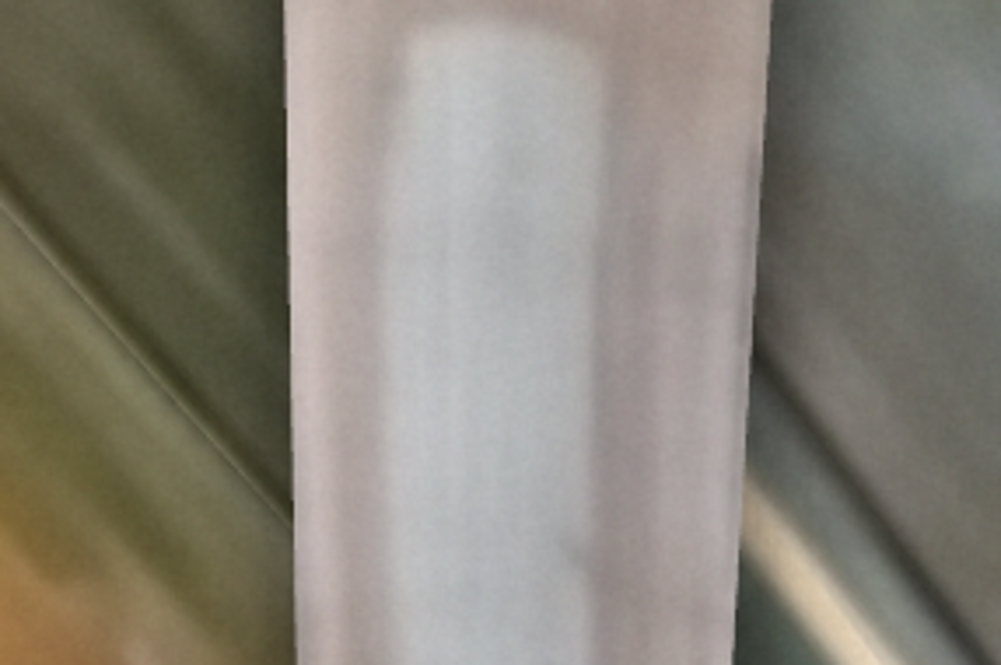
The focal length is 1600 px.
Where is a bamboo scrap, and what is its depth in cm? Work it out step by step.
Location: (558, 82)
Opposite edges: (290, 365), (749, 365)
Size in pixels = 749 - 290 = 459 px
Real size ≈ 4.4 cm
Distance from the camera = focal length * real size / size in pixels = 1600 * 4.4 / 459 = 15.3 cm
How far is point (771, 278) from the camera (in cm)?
15.9
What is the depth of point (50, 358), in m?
0.162
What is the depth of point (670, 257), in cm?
15.0
